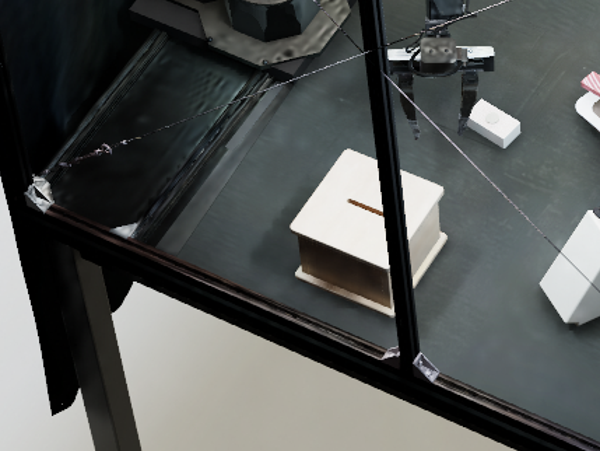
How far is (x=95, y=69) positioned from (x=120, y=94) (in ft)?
0.23

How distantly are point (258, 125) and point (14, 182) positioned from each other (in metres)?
0.35

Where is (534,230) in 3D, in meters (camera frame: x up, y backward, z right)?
(-0.007, -4.466, 0.313)

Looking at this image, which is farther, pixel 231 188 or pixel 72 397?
pixel 72 397

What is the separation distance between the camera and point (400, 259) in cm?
412.5

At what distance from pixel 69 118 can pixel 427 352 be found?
667 mm

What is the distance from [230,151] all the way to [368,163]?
0.26 metres

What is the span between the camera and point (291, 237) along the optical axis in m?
4.49

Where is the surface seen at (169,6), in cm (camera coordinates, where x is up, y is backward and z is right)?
(30.7, -471.7, -18.3)

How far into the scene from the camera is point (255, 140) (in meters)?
4.60

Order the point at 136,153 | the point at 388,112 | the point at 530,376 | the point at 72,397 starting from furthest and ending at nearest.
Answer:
the point at 72,397
the point at 136,153
the point at 530,376
the point at 388,112

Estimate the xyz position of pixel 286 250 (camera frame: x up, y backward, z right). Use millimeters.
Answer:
(-33, -4482, -19)

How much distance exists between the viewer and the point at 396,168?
13.130 feet

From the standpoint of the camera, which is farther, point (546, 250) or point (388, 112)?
point (546, 250)

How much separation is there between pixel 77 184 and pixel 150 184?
100 millimetres

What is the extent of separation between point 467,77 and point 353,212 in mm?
248

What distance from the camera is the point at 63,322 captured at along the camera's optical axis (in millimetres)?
4859

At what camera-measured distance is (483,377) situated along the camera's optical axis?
4328 mm

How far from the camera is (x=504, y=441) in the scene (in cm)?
436.3

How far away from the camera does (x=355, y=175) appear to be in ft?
14.46

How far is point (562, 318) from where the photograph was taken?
14.249ft

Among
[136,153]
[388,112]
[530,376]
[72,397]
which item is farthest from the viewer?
[72,397]

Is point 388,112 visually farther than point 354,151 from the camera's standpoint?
No
